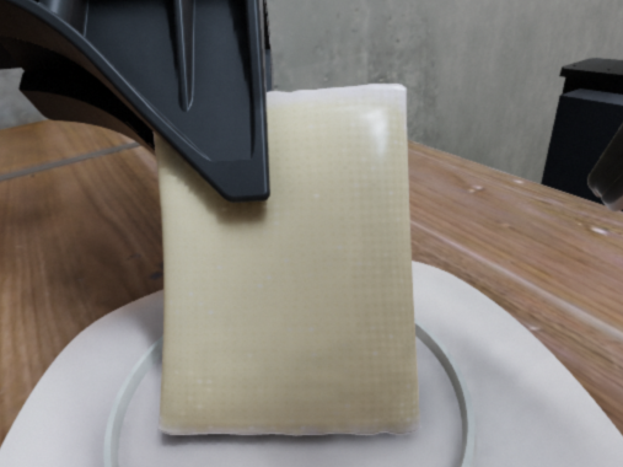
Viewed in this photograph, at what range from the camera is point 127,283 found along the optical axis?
26.3 cm

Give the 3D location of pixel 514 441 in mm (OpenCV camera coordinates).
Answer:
(62, 64, 139)

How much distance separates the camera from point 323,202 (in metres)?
0.131

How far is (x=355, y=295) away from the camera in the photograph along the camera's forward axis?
0.425ft

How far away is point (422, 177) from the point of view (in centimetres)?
36.2

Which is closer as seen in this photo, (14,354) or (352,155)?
(352,155)

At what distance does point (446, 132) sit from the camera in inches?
42.93

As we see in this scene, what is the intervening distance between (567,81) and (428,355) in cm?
52.5

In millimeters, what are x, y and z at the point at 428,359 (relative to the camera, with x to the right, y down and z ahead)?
(42, 46, 166)

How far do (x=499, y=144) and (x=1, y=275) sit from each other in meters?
1.193

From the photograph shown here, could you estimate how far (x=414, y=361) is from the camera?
133mm

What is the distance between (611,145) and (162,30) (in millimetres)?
126

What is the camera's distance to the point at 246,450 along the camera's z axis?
0.136 m

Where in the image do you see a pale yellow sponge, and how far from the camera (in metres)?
(291, 341), 0.129 metres

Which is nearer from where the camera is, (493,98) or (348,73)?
(348,73)

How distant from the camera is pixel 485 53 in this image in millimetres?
1060

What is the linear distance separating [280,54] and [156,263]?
61.1 centimetres

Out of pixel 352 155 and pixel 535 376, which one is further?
pixel 535 376
